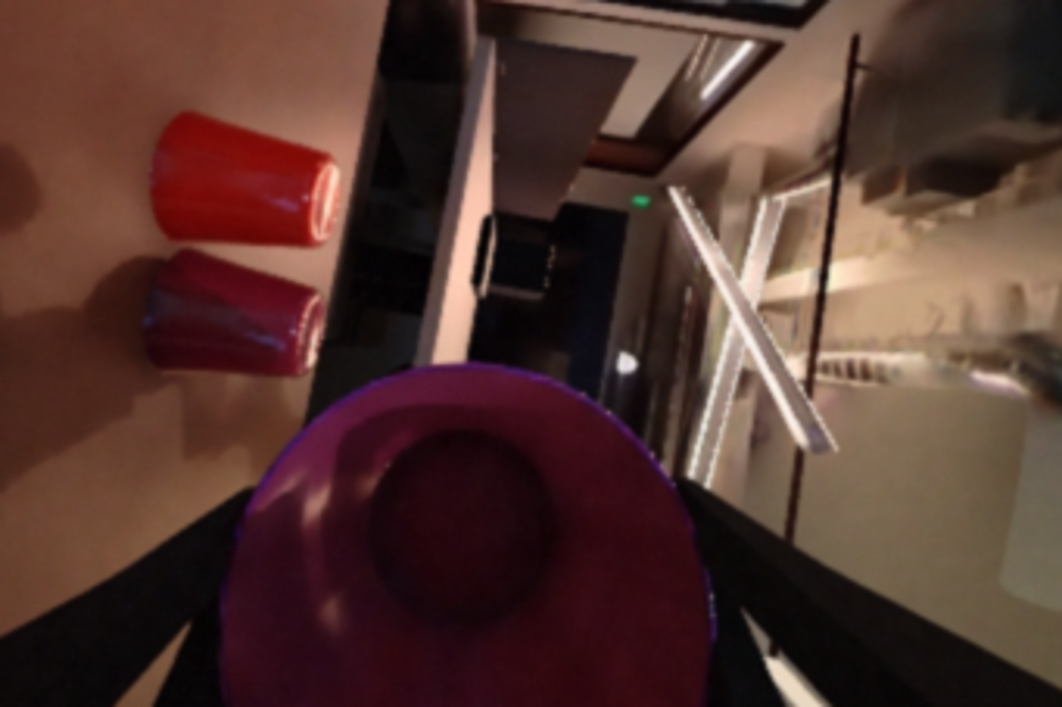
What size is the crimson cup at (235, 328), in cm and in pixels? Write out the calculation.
Real size ≈ 9.8 cm
Edge pixels: (146, 299), (317, 356)
Size in pixels = √((317 - 146)² + (356 - 299)²) = 180 px
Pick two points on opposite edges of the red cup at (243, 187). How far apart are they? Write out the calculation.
Real size ≈ 6.4 cm
Edge pixels: (226, 245), (261, 133)
Size in pixels = √((261 - 226)² + (245 - 133)²) = 117 px
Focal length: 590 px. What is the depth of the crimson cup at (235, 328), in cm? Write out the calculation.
Depth = focal length × real size / size in pixels = 590 × 9.8 / 180 = 32.1 cm
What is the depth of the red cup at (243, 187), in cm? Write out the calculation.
Depth = focal length × real size / size in pixels = 590 × 6.4 / 117 = 32.3 cm
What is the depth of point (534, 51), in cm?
119.5
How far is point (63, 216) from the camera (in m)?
0.252
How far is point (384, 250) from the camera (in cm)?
145.7
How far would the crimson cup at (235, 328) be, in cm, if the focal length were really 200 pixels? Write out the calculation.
Depth = focal length × real size / size in pixels = 200 × 9.8 / 180 = 10.9 cm
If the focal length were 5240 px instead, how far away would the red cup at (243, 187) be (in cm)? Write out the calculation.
Depth = focal length × real size / size in pixels = 5240 × 6.4 / 117 = 286.6 cm
